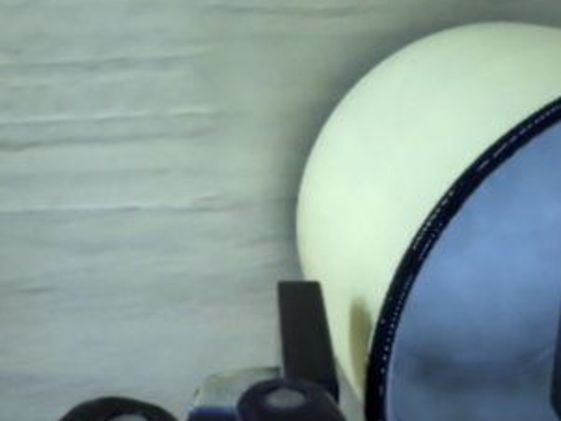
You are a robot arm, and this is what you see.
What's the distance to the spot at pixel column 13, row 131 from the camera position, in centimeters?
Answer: About 21.6 cm.
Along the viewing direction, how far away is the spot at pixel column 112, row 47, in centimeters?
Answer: About 21.5 cm.
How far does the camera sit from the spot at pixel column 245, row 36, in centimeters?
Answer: About 21.9 cm.
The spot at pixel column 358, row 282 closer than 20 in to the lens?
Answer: Yes.
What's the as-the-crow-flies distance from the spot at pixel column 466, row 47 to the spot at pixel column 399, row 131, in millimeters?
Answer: About 26 mm.
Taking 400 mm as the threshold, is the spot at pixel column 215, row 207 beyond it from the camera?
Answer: No.
